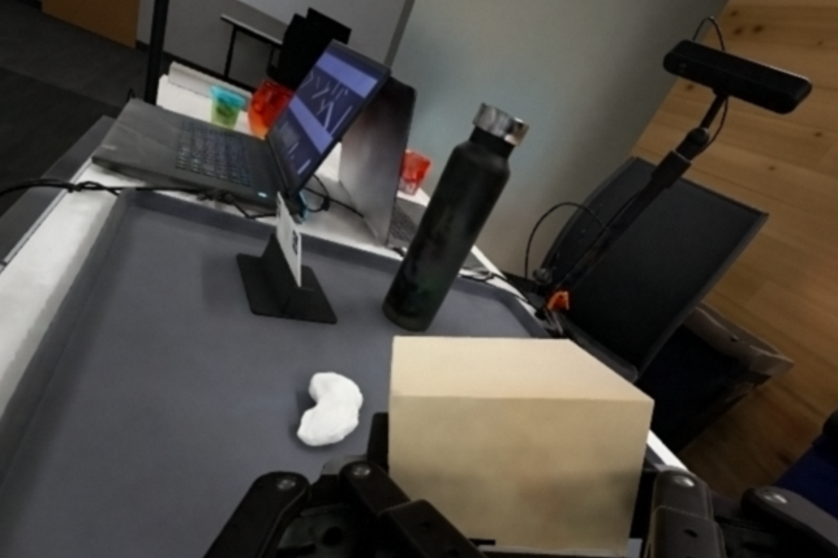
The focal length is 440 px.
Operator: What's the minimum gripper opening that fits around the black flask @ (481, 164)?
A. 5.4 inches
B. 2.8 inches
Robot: B. 2.8 inches
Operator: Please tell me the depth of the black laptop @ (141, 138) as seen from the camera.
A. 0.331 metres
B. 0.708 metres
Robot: B. 0.708 metres
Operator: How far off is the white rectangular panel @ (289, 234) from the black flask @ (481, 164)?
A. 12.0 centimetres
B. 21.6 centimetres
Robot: B. 21.6 centimetres
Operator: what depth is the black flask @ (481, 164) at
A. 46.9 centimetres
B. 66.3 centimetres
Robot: A. 46.9 centimetres
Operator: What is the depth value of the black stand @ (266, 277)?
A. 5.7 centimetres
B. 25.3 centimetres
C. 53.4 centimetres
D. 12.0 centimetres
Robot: C. 53.4 centimetres
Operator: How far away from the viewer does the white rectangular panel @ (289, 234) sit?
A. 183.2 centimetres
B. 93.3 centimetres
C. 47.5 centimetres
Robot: C. 47.5 centimetres
